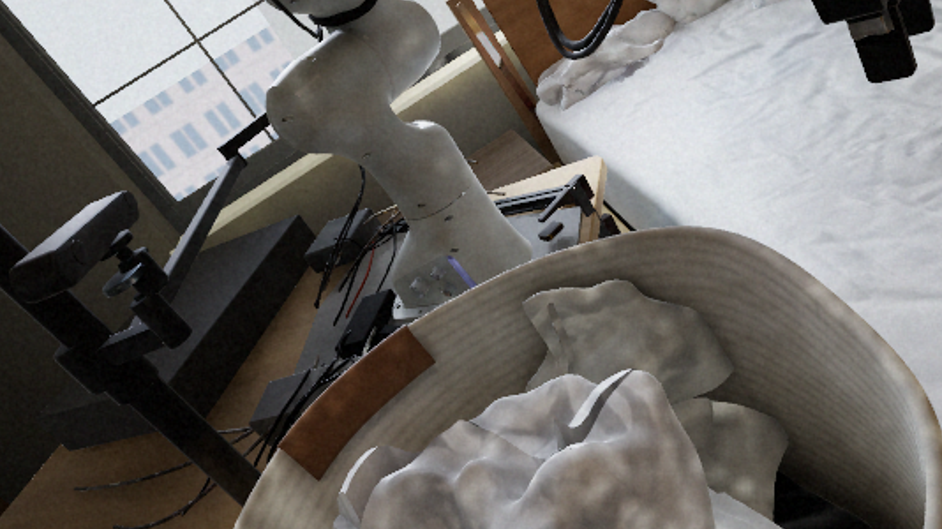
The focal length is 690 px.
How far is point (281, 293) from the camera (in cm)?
128.3
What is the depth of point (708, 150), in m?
1.20
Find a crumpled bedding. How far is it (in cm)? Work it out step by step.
Position in the image: (635, 48)
Edges: (541, 99), (670, 16)
Size in the image = sqrt((670 - 541)^2 + (99 - 16)^2) = 153 px
Actual size: about 38.0 cm
Distance from the camera = focal length * actual size / size in the image = 690 * 38.0 / 153 = 171.4 cm
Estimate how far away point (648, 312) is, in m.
0.50
